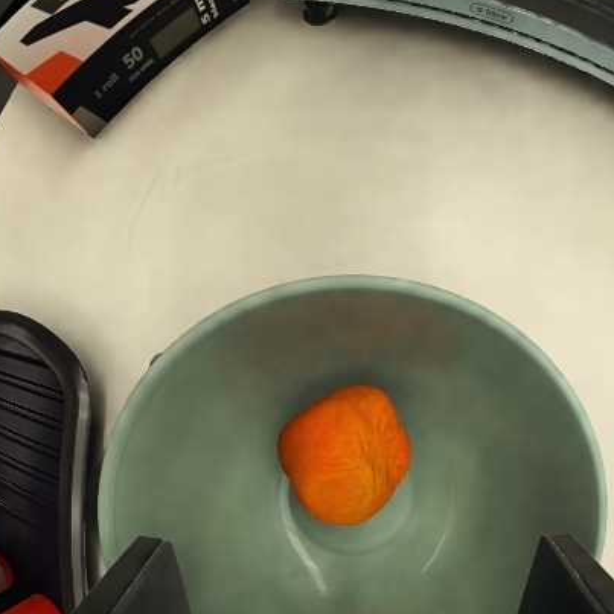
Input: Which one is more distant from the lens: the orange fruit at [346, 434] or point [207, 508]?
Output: Point [207, 508].
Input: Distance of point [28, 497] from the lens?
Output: 0.196 metres.
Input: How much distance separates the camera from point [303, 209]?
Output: 0.216 metres.
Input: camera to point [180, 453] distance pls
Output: 0.139 metres.
